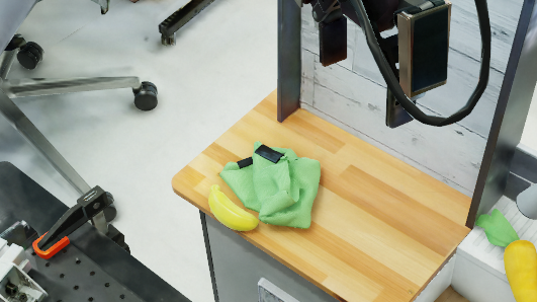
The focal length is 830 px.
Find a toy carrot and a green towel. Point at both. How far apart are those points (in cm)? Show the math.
Toy carrot: at (522, 269), depth ≈ 105.1 cm
Green towel: at (277, 186), depth ≈ 116.2 cm
Offset across the image ≈ 32.2 cm
Depth offset = 116.2 - 105.1 = 11.1 cm
Total distance = √(offset across the image² + depth offset²) = √(32.2² + 11.1²) = 34.1 cm
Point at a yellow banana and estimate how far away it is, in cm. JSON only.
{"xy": [231, 210], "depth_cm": 115.1}
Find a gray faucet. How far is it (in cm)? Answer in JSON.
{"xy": [532, 204], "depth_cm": 96.8}
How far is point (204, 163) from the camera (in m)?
1.254
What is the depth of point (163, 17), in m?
2.418
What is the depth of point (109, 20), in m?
2.431
